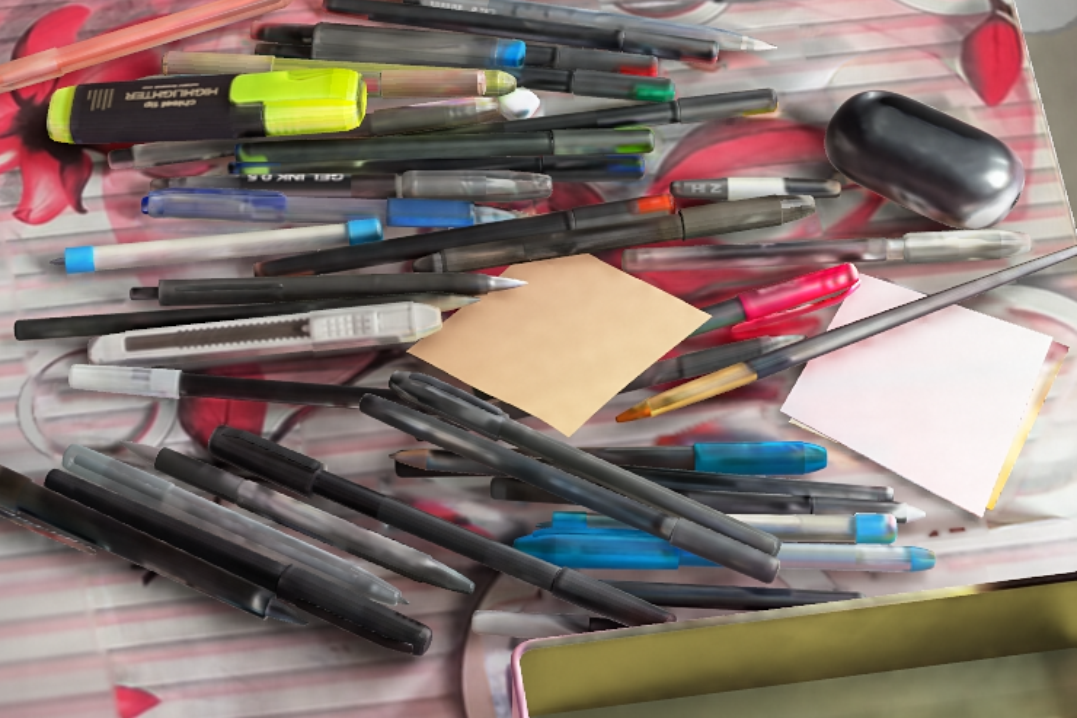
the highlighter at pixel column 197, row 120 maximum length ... 7 cm.
